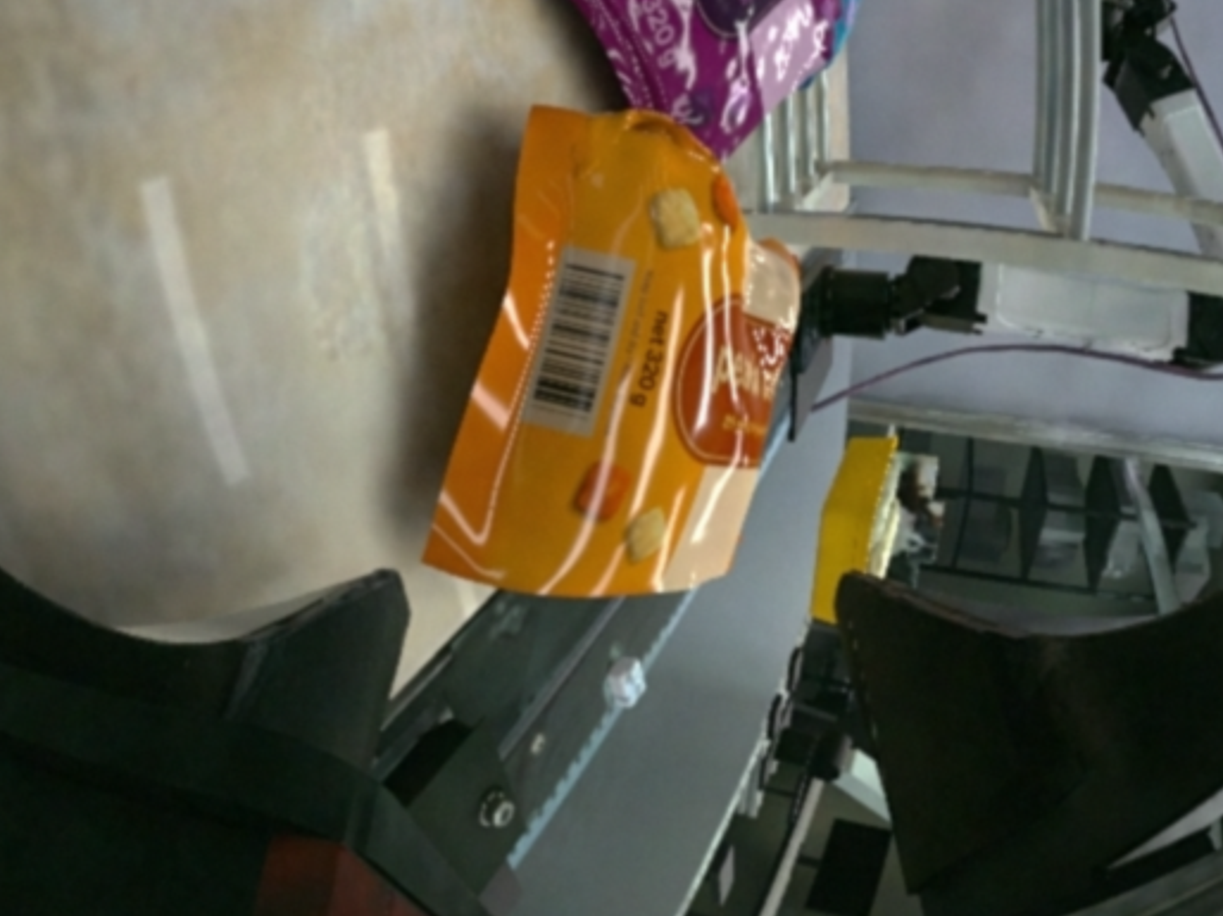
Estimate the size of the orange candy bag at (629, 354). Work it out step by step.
Physical size ~ 12.9 cm
Endpoints: (571, 596), (684, 126)
Apparent size = sqrt((684 - 571)**2 + (596 - 126)**2) = 483 px
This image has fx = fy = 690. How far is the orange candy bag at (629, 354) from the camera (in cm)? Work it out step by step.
Depth = focal length * physical size / apparent size = 690 * 12.9 / 483 = 18.4 cm
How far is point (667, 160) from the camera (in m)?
0.170
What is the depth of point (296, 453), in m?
0.139
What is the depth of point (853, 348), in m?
0.936
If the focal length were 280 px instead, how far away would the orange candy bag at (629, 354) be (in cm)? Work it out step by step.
Depth = focal length * physical size / apparent size = 280 * 12.9 / 483 = 7.5 cm
